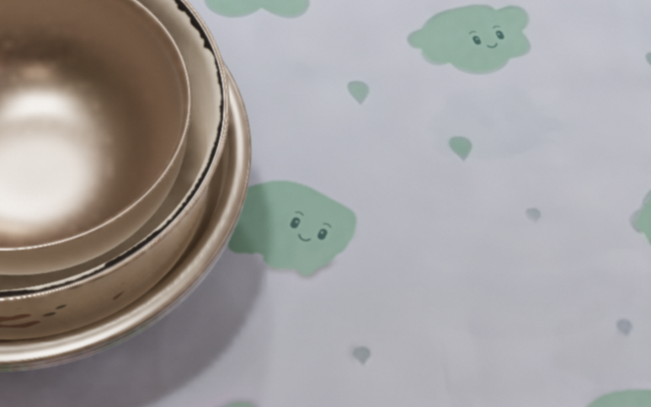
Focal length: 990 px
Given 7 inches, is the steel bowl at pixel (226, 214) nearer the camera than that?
No
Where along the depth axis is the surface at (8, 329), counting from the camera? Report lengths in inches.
14.5 inches
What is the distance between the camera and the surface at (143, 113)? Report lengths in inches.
16.9 inches
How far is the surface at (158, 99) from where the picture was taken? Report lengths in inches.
16.6 inches
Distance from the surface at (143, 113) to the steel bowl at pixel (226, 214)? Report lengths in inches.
2.8 inches
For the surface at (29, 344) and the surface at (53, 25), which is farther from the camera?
The surface at (53, 25)
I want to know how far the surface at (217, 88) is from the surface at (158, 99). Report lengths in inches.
2.0 inches
